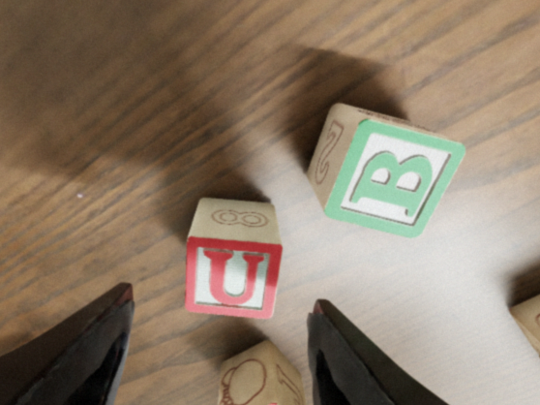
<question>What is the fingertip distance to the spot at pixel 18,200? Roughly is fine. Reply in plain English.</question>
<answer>10 cm from the fingertips.</answer>
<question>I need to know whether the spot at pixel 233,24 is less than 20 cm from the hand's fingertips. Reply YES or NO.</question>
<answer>YES</answer>
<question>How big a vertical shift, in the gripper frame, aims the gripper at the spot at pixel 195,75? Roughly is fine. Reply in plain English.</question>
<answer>Around 6 cm up, I think.</answer>
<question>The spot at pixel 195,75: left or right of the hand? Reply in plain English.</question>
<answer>Left, no doubt.</answer>
